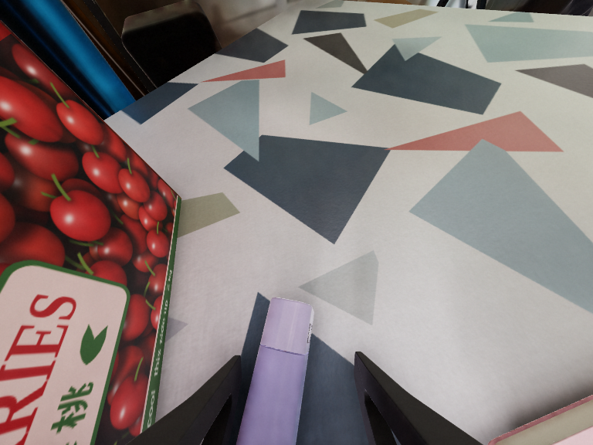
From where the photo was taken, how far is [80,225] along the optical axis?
91 mm

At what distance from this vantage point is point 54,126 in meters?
0.09

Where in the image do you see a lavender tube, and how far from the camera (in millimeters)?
(264, 402), 76 millimeters

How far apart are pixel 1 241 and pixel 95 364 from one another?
5.7 centimetres

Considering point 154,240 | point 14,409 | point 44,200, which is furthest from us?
point 154,240

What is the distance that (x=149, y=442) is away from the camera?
1.95 inches

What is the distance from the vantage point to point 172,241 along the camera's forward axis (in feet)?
0.51

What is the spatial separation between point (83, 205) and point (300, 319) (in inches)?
4.51

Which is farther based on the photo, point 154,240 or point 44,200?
point 154,240

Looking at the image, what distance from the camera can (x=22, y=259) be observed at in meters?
0.07

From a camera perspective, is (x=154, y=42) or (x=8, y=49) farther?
(x=154, y=42)

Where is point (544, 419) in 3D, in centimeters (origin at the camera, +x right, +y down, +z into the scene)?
(10.0, 7.9, 8.1)

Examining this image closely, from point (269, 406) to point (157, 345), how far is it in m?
0.08

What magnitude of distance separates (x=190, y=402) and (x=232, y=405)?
1.25 inches

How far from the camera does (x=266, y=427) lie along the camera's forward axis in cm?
7.3

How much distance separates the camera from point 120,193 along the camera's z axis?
118 millimetres

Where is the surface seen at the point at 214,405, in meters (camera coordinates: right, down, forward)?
(-0.028, 0.062, 0.069)

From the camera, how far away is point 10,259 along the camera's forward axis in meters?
0.07
